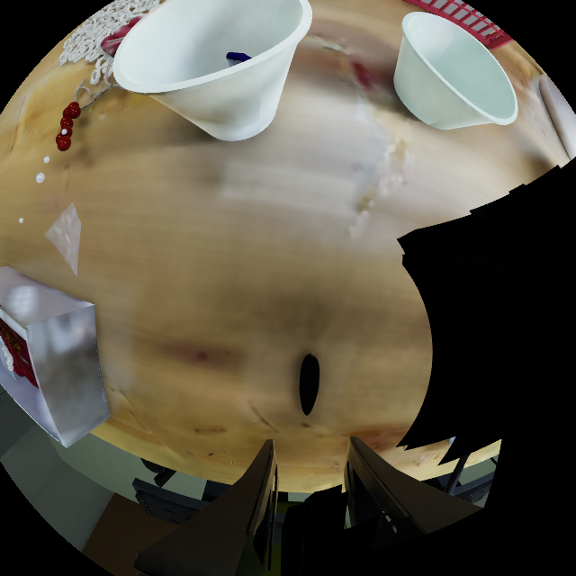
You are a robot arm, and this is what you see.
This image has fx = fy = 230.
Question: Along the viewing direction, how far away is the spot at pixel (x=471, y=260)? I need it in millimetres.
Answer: 14 millimeters

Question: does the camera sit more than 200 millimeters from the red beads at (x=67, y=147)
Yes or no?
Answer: no

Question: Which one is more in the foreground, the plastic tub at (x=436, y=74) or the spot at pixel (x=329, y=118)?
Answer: the plastic tub at (x=436, y=74)

